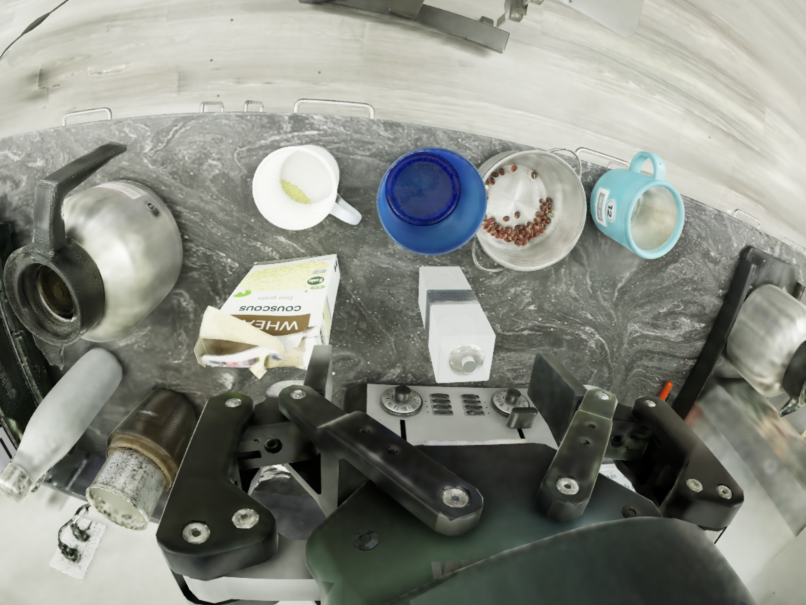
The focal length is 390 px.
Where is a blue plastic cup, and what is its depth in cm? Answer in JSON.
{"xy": [443, 205], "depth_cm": 33.8}
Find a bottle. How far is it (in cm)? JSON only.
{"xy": [85, 398], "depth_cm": 42.2}
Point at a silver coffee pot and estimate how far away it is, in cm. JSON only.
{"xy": [136, 239], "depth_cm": 33.1}
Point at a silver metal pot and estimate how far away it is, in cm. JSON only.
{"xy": [529, 191], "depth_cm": 38.4}
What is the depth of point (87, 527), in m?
0.499
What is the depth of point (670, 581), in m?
0.027
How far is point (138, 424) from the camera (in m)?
0.440
